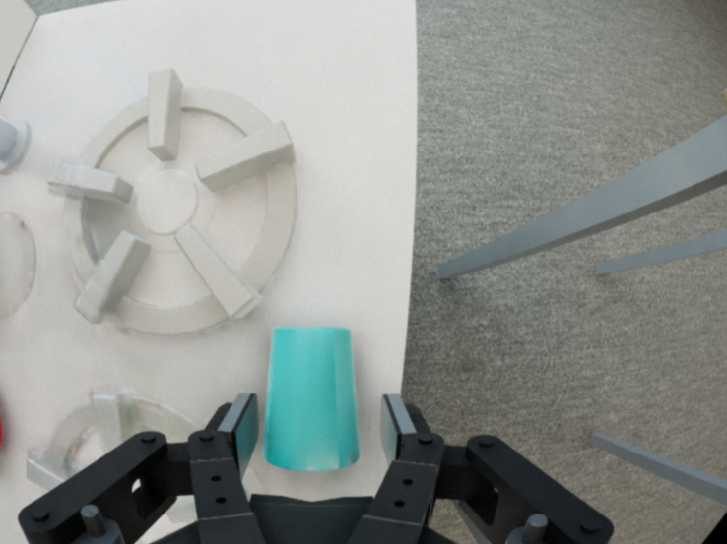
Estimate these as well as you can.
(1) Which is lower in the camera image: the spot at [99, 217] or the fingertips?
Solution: The fingertips are lower in the camera image.
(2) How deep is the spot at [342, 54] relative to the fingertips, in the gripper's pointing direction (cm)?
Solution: That'd be 5.6 centimetres.
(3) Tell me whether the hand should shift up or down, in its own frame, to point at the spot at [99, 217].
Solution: Shift up.
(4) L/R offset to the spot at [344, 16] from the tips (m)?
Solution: Around 0.013 metres right.
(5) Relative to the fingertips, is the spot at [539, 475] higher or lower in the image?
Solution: The spot at [539, 475] is lower in the image.
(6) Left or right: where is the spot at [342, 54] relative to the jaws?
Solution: Pretty sure it's right.
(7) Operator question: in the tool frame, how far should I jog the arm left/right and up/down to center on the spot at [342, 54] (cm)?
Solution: Move 1.1 centimetres right and 17.6 centimetres up.
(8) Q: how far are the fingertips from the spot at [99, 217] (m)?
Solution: 0.151 metres.
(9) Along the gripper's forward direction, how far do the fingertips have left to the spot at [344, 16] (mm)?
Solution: 62 millimetres.
